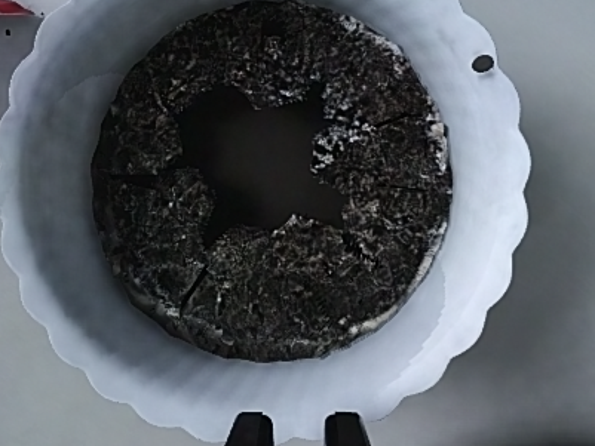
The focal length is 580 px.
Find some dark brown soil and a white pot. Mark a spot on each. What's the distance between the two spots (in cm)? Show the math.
Dark brown soil: at (432, 230), depth ~ 15.1 cm
White pot: at (39, 246), depth ~ 13.1 cm
Gap in the image plane ~ 9.9 cm
Depth gap = 15.1 - 13.1 = 2.0 cm
Total distance = sqrt(gap in the image plane**2 + depth gap**2) = sqrt(9.9**2 + 2.0**2) = 10.1 cm
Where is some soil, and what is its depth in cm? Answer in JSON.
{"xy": [267, 89], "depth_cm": 14.4}
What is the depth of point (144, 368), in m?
0.142
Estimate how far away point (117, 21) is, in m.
0.123
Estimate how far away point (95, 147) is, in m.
0.153
